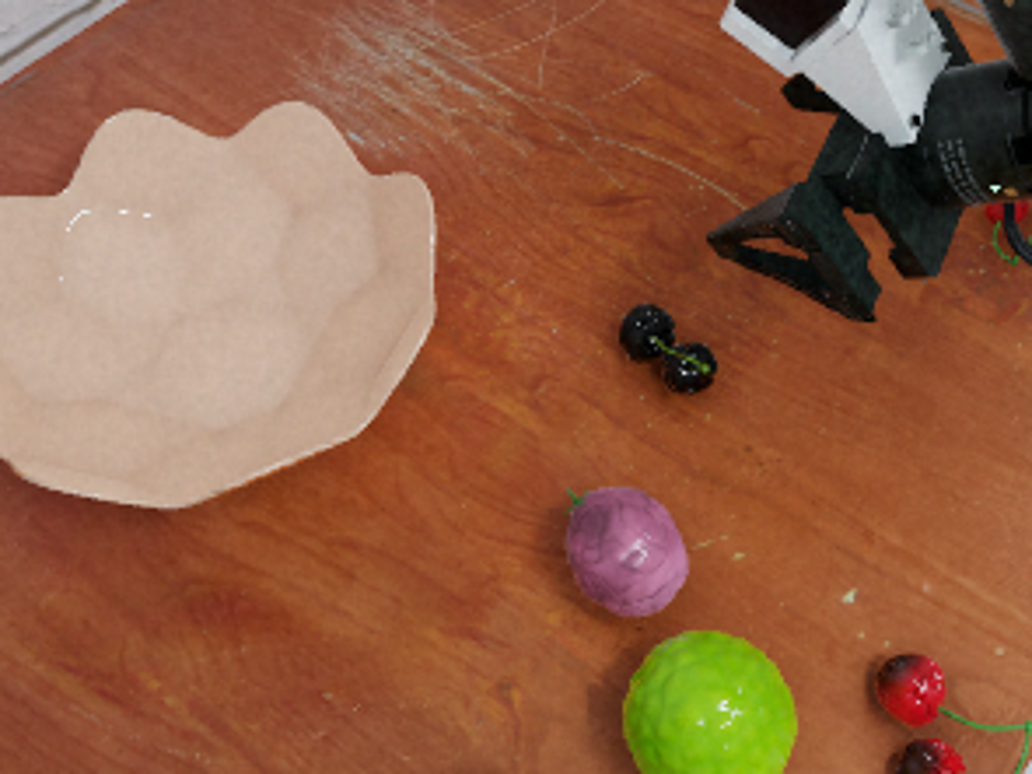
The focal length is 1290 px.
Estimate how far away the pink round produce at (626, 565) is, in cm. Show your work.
Actual size ≈ 5.7 cm
Opposite edges: (626, 486), (626, 616)
Size in the image = 616 - 486 = 130 px
Depth = focal length · actual size / size in the image = 1290 · 5.7 / 130 = 56.6 cm
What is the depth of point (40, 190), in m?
0.757
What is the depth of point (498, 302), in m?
0.717
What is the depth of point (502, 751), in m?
0.566
